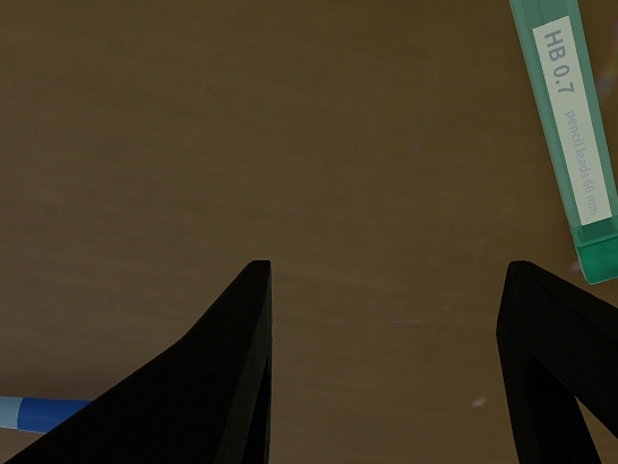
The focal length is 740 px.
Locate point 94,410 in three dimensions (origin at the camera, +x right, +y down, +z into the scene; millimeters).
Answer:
(-17, 14, 60)

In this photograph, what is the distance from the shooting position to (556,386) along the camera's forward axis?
0.101 meters

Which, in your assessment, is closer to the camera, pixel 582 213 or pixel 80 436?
pixel 80 436

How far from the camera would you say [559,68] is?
0.140m

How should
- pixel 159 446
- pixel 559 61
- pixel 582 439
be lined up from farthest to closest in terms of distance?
pixel 559 61
pixel 582 439
pixel 159 446

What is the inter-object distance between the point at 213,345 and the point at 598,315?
4.3cm

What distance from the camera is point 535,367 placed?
10.1 centimetres

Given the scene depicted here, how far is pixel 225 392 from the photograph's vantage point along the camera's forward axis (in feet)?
0.207

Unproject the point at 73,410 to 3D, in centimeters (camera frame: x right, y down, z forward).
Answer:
(-6.6, 5.0, 20.6)

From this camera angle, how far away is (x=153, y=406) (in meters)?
0.060

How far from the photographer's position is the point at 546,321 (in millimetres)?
93

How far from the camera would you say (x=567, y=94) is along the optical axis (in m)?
0.144

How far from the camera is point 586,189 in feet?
0.519

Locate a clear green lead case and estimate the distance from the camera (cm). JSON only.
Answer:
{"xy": [574, 147], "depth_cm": 15.1}

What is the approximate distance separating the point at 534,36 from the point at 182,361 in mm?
97

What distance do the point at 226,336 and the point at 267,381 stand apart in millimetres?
27

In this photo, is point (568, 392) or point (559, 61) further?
point (559, 61)
